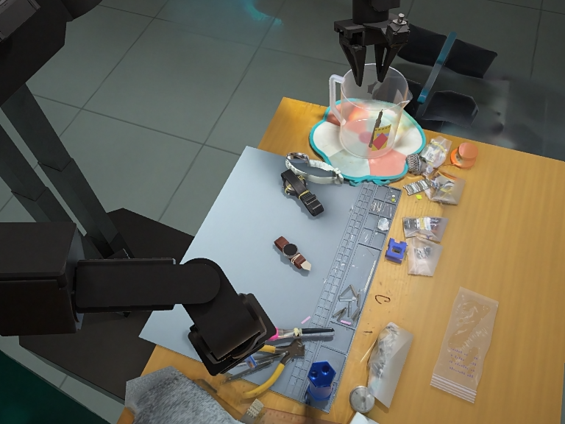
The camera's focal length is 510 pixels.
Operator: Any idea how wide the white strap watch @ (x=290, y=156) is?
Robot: Approximately 4.5 cm.
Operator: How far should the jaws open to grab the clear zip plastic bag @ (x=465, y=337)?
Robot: Approximately 6.8 cm.
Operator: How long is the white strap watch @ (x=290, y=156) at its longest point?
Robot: Approximately 12.1 cm.
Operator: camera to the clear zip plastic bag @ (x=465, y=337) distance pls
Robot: Approximately 79.8 cm.
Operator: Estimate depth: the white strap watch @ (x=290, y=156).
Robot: Approximately 98.4 cm.
